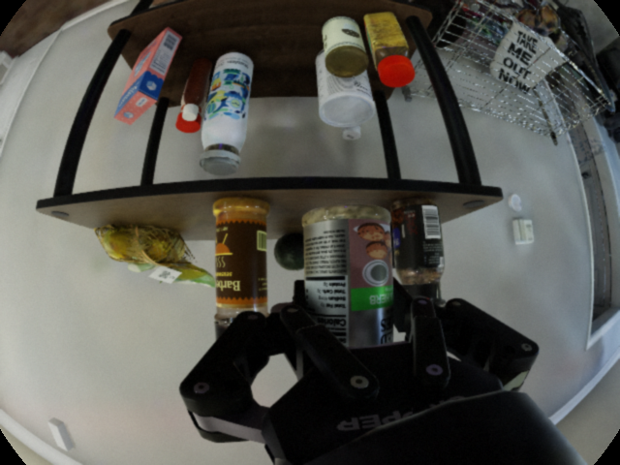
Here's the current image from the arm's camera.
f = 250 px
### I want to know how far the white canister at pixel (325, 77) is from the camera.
Roughly 39.4 centimetres.

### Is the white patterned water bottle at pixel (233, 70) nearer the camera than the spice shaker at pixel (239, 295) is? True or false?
False.

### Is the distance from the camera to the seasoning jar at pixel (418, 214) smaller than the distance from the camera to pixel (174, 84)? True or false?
True.

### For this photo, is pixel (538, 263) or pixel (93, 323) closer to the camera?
Pixel (93, 323).

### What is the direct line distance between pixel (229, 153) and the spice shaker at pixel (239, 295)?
Roughly 23.4 centimetres.

